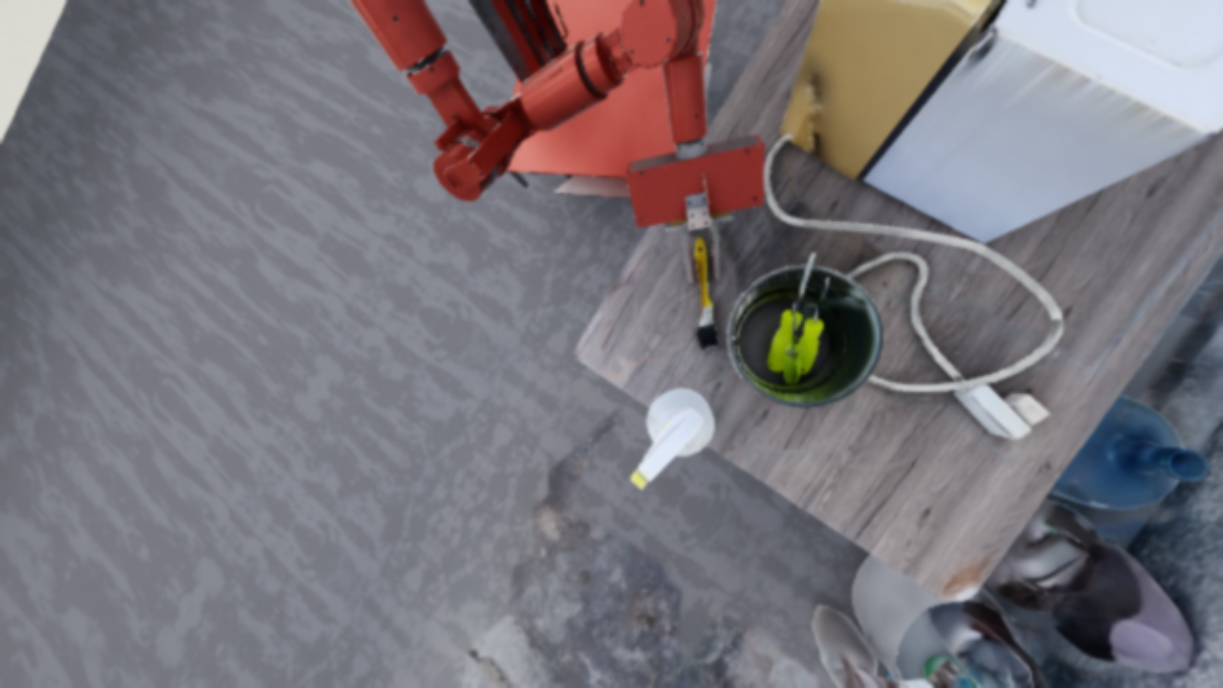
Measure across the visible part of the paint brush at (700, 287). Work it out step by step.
Physical size ≈ 14.8 cm
Opposite edges: (695, 253), (709, 347)
Size in pixels = √((709 − 695)² + (347 − 253)²) = 95 px
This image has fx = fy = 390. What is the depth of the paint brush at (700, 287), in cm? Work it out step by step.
Distance = focal length × physical size ÷ size in pixels = 390 × 14.8 ÷ 95 = 60.8 cm
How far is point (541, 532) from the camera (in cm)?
136.3
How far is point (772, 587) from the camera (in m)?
1.162
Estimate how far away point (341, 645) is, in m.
1.513
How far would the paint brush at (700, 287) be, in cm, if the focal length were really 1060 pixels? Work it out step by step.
Distance = focal length × physical size ÷ size in pixels = 1060 × 14.8 ÷ 95 = 165.1 cm
